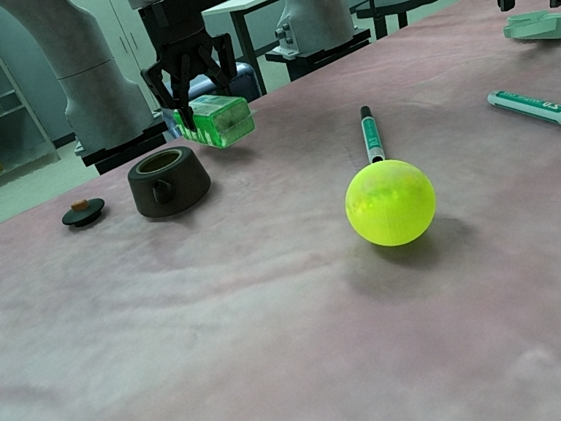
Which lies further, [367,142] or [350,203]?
[367,142]

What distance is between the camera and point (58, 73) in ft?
2.38

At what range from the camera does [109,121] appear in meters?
0.76

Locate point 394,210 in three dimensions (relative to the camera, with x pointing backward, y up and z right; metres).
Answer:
(-0.307, 0.000, 0.080)

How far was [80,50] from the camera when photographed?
70.5 centimetres

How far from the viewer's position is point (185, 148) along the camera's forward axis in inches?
20.55

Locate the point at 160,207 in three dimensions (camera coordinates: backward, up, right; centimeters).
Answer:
(-48.8, 0.4, -14.1)

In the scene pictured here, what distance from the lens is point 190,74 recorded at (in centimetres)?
56.5

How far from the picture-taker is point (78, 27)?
694 millimetres

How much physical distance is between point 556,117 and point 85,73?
69.1 centimetres

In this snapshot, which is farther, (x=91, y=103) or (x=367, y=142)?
(x=91, y=103)

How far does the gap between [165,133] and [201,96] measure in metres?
0.48

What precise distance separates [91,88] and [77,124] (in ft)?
0.26

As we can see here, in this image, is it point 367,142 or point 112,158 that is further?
point 112,158

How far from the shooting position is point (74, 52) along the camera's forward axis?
70.2cm

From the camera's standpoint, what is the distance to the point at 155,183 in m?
0.45

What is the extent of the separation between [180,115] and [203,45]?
0.10 metres
